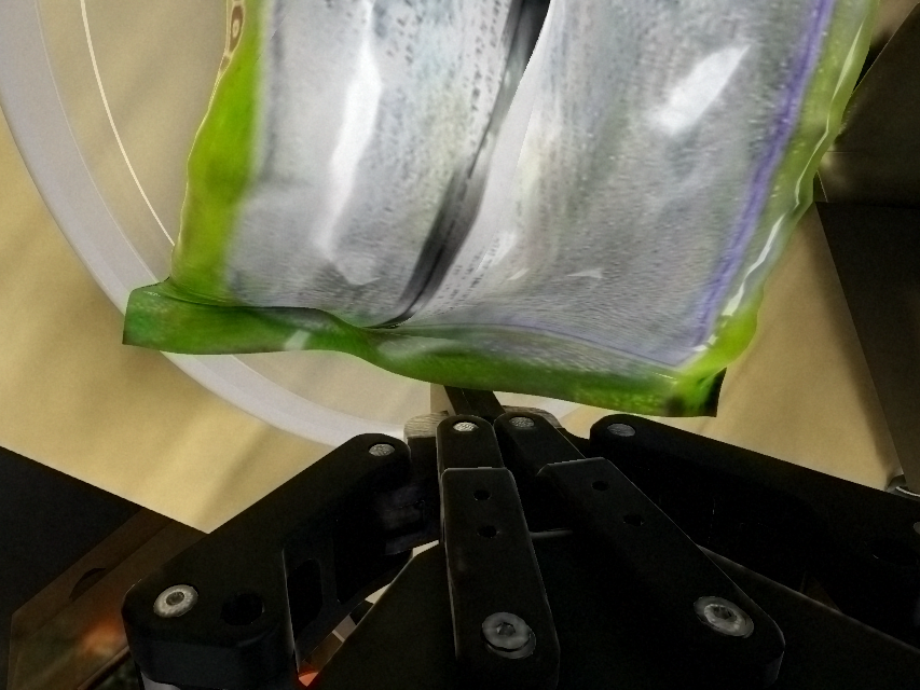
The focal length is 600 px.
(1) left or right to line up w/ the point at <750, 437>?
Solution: Right.
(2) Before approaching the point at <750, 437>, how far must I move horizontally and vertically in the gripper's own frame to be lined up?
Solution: 0.176 metres to the right; 0.078 metres down.
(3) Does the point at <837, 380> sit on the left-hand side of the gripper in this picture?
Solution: Nope.
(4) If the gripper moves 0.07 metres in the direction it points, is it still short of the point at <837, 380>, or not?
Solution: Yep.
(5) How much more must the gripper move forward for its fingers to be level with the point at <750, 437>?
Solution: 0.105 metres.
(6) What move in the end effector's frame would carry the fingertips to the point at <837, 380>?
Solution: 0.242 metres to the right; 0.061 metres down; 0.135 metres forward.
